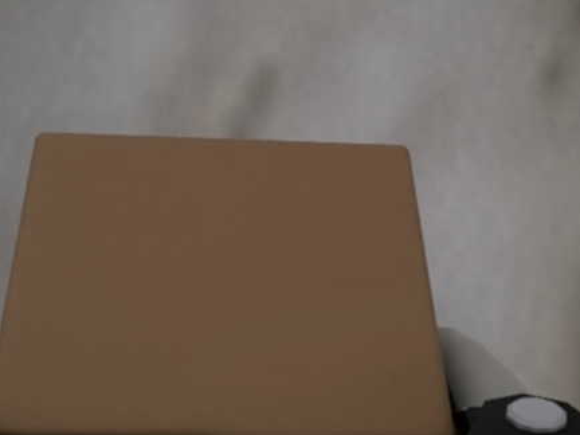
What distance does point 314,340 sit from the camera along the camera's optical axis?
5.53 inches

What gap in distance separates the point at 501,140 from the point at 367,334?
4.64 inches

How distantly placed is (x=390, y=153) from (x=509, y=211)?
0.082m

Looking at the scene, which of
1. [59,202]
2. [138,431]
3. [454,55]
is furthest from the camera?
[454,55]

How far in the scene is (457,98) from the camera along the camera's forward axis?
0.833 feet

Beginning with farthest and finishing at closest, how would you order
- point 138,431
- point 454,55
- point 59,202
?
point 454,55
point 59,202
point 138,431

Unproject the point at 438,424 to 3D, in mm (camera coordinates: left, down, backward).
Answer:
(-18, 25, -133)

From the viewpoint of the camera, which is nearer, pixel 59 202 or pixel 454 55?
pixel 59 202

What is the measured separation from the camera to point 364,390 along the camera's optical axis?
0.445 feet

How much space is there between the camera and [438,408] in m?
0.135

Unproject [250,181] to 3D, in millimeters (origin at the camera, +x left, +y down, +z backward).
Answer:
(6, -5, -160)

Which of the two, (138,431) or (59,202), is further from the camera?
(59,202)

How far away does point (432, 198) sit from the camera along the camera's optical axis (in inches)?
9.55

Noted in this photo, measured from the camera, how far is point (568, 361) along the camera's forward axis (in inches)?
8.91

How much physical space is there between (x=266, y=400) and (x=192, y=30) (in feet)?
0.479

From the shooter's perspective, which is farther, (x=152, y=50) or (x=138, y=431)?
(x=152, y=50)

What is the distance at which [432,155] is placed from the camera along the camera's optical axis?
247mm

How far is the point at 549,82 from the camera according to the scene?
0.256 m

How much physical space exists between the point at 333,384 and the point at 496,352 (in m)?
0.098

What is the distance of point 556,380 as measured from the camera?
0.736 ft

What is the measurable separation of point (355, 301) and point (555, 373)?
93 mm

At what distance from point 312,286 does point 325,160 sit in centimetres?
2.5

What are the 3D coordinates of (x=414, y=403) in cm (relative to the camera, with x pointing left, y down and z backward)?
(-1.5, 2.2, -13.5)
